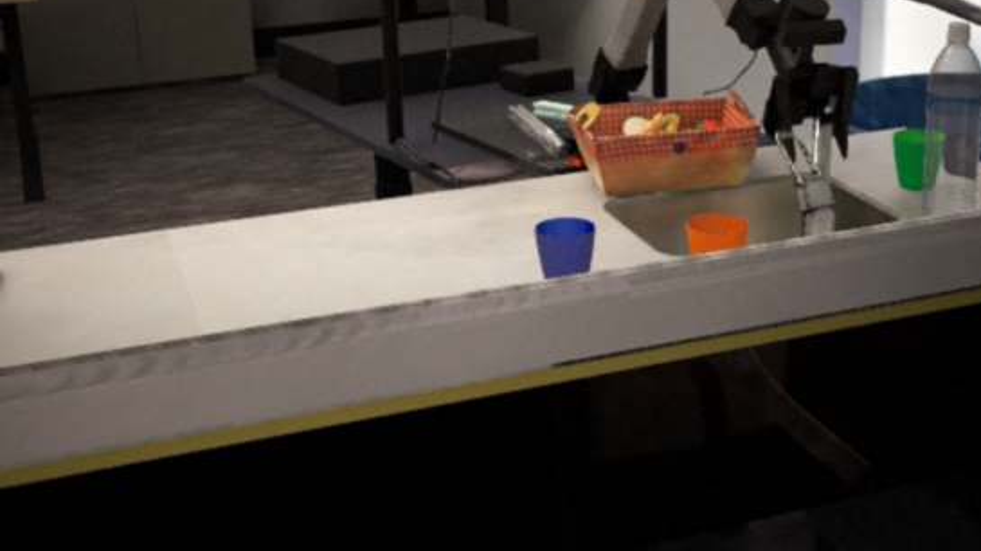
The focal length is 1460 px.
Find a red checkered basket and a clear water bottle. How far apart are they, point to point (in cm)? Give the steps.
Red checkered basket: pixel (665, 162), depth ≈ 217.5 cm
Clear water bottle: pixel (940, 191), depth ≈ 195.6 cm
Gap across the image ≈ 35.8 cm
Depth gap = 217.5 − 195.6 = 21.9 cm
Distance = √(gap across the image² + depth gap²) = √(35.8² + 21.9²) = 42.0 cm
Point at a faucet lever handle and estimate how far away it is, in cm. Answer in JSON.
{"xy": [818, 197], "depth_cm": 190.3}
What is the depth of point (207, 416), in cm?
150.7
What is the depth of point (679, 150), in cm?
217.0
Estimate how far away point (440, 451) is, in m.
1.658
